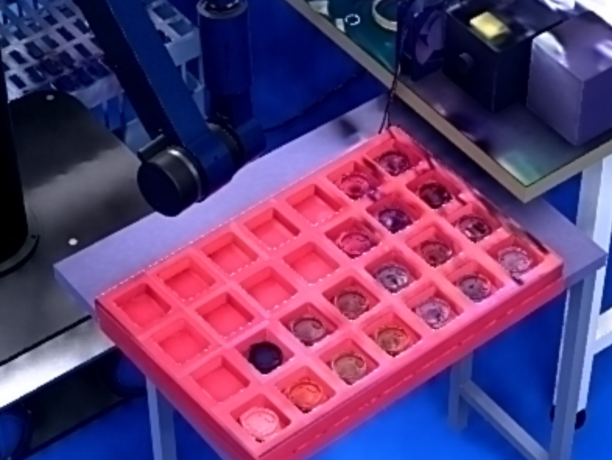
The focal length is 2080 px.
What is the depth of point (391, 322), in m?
2.768
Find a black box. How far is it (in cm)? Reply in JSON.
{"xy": [466, 60], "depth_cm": 289.2}
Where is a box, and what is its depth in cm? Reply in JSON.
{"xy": [570, 53], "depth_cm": 282.2}
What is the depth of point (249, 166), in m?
3.023
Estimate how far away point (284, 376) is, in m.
2.679
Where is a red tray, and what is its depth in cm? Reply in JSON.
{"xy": [287, 273], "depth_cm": 280.1}
